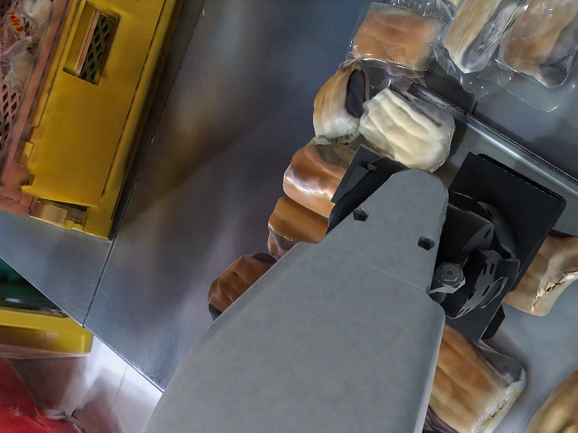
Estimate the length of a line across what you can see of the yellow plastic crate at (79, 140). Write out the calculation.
Physical span ≈ 17.7 cm
Edges: (40, 87), (146, 121)
Span in pixels = √((146 − 40)² + (121 − 87)²) = 111 px
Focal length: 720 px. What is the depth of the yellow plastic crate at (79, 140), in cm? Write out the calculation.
Depth = focal length × physical span / span in pixels = 720 × 17.7 / 111 = 114.8 cm
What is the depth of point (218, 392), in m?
0.26
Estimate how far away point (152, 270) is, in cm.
105.6
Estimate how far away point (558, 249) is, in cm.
49.5
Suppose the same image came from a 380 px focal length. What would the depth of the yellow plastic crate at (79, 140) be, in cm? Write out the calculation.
Depth = focal length × physical span / span in pixels = 380 × 17.7 / 111 = 60.6 cm
